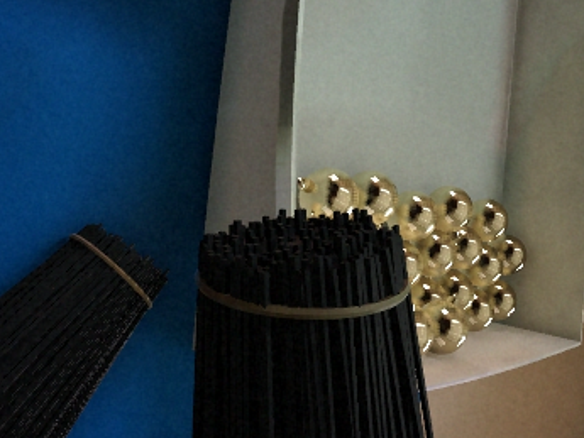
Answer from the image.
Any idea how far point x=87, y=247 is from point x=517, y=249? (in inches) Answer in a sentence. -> The straight-line distance between point x=87, y=247 and point x=517, y=249 is 12 inches.
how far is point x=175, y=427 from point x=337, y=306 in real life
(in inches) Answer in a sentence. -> Measured in 3D, the distance from point x=337, y=306 to point x=175, y=427 is 8 inches.
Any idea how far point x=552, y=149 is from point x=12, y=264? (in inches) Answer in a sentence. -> The segment joining point x=552, y=149 and point x=12, y=264 has a length of 14 inches.
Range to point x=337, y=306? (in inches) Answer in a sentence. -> The estimated depth of point x=337, y=306 from the camera is 3 inches.
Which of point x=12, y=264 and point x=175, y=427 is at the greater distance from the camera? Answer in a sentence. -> Of point x=12, y=264 and point x=175, y=427, the one sitting further away is point x=175, y=427.
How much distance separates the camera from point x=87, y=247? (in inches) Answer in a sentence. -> The camera is separated from point x=87, y=247 by 8 inches.
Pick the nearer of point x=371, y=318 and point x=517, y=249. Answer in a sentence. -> From the camera's viewpoint, the closer of point x=371, y=318 and point x=517, y=249 is point x=371, y=318.
